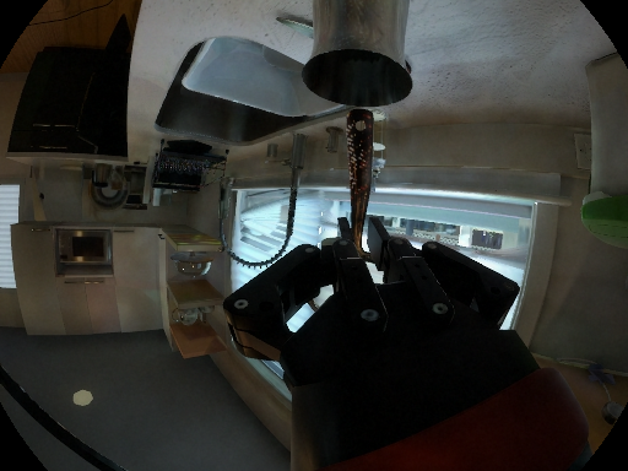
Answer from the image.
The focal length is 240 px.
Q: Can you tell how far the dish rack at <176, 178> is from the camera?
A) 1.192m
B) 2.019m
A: A
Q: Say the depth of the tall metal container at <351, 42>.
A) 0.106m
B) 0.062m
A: A
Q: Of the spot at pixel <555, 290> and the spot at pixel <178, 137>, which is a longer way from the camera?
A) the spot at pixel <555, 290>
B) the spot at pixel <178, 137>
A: B
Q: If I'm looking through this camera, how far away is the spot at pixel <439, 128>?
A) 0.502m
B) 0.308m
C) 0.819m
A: A
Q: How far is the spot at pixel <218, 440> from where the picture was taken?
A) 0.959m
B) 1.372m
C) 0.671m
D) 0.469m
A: A
